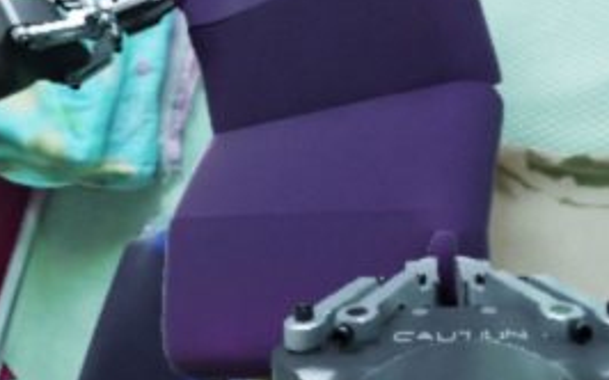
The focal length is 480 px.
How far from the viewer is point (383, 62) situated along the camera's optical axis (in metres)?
0.30

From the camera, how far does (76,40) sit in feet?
1.29

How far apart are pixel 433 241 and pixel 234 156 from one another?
7.76 inches

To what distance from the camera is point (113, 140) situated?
26.38 inches

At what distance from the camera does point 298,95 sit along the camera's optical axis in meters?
0.35

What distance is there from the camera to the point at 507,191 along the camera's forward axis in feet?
1.06

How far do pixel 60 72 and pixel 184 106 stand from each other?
29.5 centimetres

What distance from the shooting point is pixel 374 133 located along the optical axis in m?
0.29

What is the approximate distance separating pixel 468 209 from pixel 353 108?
0.379 feet

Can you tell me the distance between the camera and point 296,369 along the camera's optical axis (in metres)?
0.12

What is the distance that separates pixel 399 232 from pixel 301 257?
0.06 m

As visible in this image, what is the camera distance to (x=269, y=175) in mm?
333

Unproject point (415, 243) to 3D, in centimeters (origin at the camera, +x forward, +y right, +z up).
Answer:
(23.6, 5.9, -2.6)

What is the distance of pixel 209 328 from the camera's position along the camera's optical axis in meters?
0.32

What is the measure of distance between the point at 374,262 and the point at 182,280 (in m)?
0.15

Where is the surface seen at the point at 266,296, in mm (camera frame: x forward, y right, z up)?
(294, -15, -59)

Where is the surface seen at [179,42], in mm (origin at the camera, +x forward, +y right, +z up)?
(695, -156, 207)
